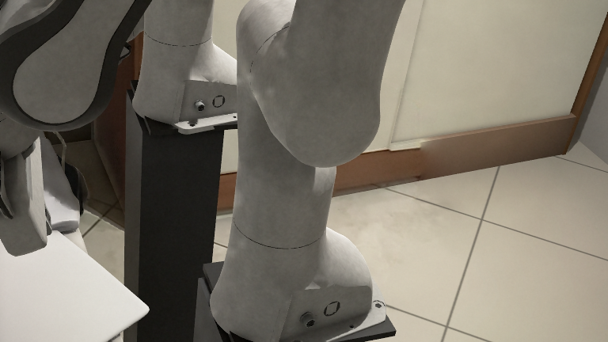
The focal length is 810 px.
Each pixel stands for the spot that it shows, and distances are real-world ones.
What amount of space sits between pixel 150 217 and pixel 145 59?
0.941 feet

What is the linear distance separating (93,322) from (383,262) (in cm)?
166.1

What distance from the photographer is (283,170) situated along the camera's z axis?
2.815 feet

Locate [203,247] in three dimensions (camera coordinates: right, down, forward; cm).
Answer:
(-18.8, 14.3, 151.1)

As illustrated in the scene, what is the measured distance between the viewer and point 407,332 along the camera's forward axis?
2408 millimetres

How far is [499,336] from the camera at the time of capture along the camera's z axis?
8.007 feet

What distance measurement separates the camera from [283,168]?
2.818 feet

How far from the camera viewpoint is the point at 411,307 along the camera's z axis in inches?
98.17

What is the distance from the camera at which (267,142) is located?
87.1cm

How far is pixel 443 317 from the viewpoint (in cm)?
247.7

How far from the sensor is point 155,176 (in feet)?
4.521

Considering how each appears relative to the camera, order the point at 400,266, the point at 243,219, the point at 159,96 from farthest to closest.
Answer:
the point at 400,266, the point at 159,96, the point at 243,219

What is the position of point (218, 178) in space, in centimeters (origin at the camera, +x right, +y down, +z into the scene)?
(-15.1, 1.3, 142.9)

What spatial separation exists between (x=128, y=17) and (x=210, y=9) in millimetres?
641

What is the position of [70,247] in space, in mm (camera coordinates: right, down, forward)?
(-346, 113, 1196)

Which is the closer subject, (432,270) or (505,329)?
(505,329)

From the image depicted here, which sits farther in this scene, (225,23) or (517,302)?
(517,302)

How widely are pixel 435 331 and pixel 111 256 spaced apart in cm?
102.3

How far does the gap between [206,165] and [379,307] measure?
0.491m

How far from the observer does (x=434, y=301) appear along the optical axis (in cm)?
252.8

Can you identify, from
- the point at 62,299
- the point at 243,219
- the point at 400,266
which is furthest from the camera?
the point at 400,266

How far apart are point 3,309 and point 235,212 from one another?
388 millimetres

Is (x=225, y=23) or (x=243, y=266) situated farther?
(x=225, y=23)
